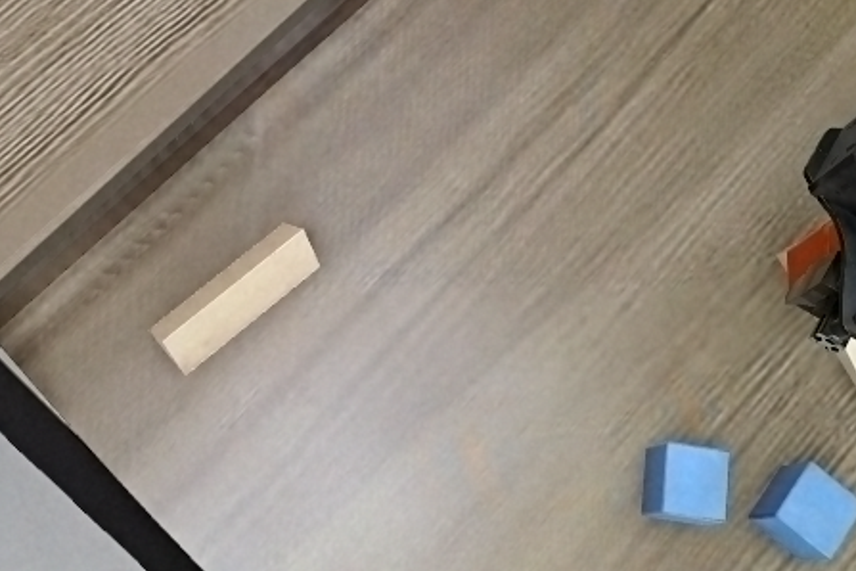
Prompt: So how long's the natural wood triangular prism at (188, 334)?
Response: 7.6 cm

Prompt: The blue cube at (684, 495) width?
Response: 3.7 cm

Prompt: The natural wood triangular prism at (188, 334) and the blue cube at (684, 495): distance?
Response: 21.5 cm

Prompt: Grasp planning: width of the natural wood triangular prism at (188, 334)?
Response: 2.4 cm

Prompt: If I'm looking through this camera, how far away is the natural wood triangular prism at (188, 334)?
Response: 51.4 cm

